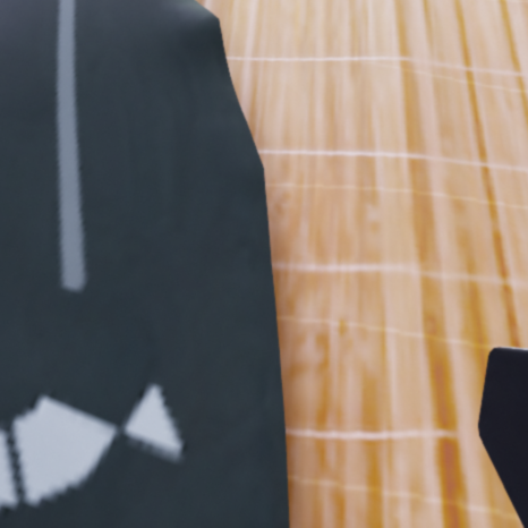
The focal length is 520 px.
Compute the x-y correction (end-effector frame, no approach) needed to point the gripper at the surface at (311, 172).
=> 0.037 metres to the right, 0.019 metres up
which way to nudge the arm for the surface at (26, 7), left or right
=> Left
where's the surface at (471, 522) from the tool tip, lateral vertical and depth
=> 0.070 metres to the right, 0.068 metres down, 0.050 metres forward
Looking at this wrist-camera photo, should the end effector go up or down to be pointed right at the surface at (26, 7)?
=> Up
Going 0.06 metres along the direction the fingers point: short of the surface at (311, 172) still? (yes/no)
=> Yes
What is the projected distance from the fingertips to the surface at (26, 7) along the approach direction?
=> Approximately 0.175 metres
